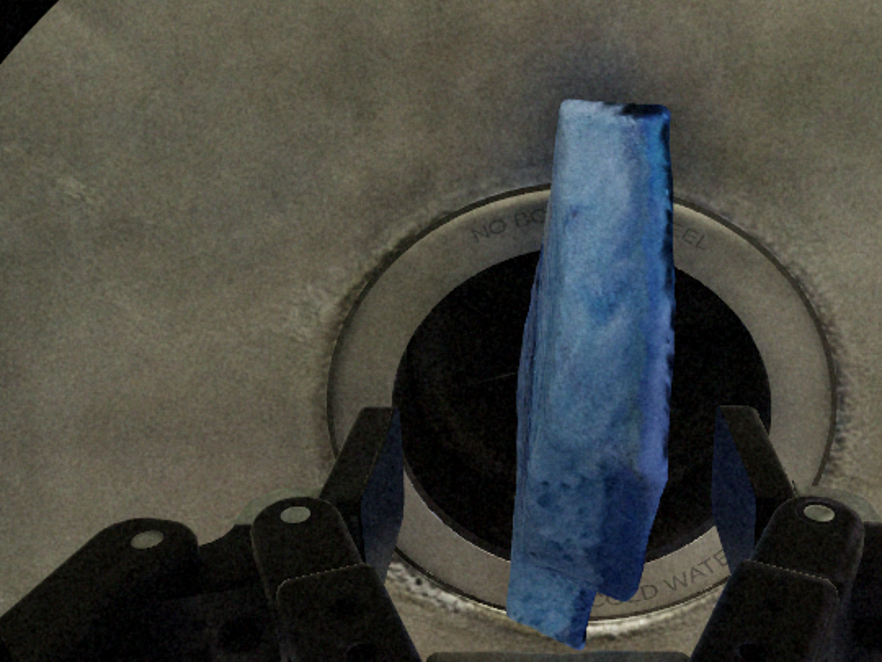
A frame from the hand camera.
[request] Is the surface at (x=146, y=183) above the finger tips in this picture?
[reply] yes
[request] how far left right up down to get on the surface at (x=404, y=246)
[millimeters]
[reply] left 33 millimetres, up 28 millimetres
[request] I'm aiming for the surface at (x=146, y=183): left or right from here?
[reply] left
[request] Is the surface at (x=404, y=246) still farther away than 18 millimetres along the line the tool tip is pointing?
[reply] yes
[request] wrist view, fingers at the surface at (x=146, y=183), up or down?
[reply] up
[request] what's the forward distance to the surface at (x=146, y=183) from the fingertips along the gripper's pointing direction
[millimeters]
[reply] 34 millimetres
